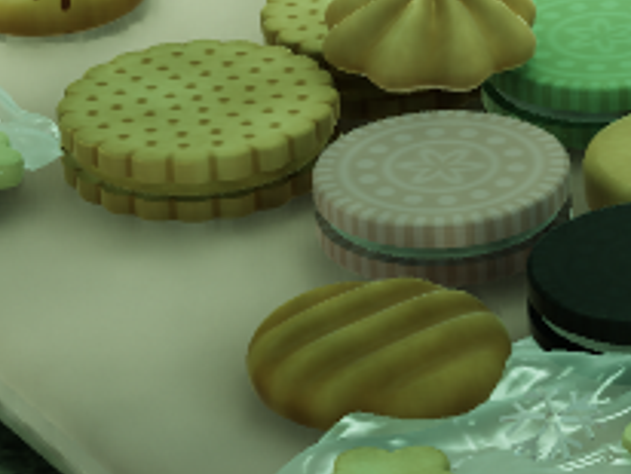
Q: Can you tell how far the swirl cookie at (488, 29) is from the camera? I need it in centimeters. A rough figure will do. Leave out the unit.
A: 86
Q: dist the surface at (411, 53) to the surface at (209, 13)? I need it in centimeters. A rough figure will do. Leave out the unit.
A: 7
Q: Say the depth of the surface at (411, 53). I need it in centimeters. A rough figure will do. Leave out the unit.
A: 85
Q: depth from camera for the surface at (366, 292)
I need it in centimeters. A rough figure will do. Leave out the unit.
A: 80
Q: What's the camera depth reading for the surface at (13, 212)? I need it in centimeters. A rough figure will do. Leave out the unit.
A: 85
Q: How far does the surface at (359, 368) lie from the point of view of this shot? I need it in centimeters. A rough figure will do. Leave out the unit.
A: 78
Q: How much distance lies between the surface at (350, 383) and the swirl cookie at (488, 29), point to point? I need it in centimeters. A rough figure will do. Leave out the unit.
A: 10
